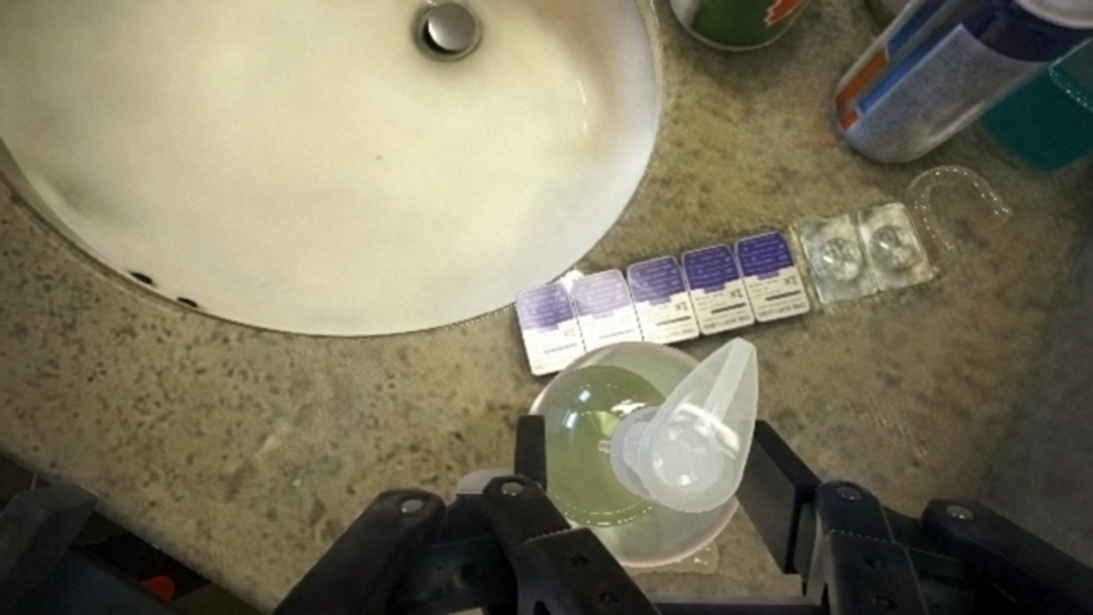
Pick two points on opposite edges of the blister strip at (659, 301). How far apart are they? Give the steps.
Real size ~ 14.7 cm
Edges: (522, 334), (797, 269)
Size in the image = sqrt((797 - 522)**2 + (334 - 269)**2) = 283 px
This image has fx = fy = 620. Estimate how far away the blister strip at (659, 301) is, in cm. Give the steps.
Depth = focal length * real size / size in the image = 620 * 14.7 / 283 = 32.2 cm
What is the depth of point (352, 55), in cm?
50.7
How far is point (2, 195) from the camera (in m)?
0.32
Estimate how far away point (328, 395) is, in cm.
31.0
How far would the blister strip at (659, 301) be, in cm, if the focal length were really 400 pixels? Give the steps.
Depth = focal length * real size / size in the image = 400 * 14.7 / 283 = 20.8 cm
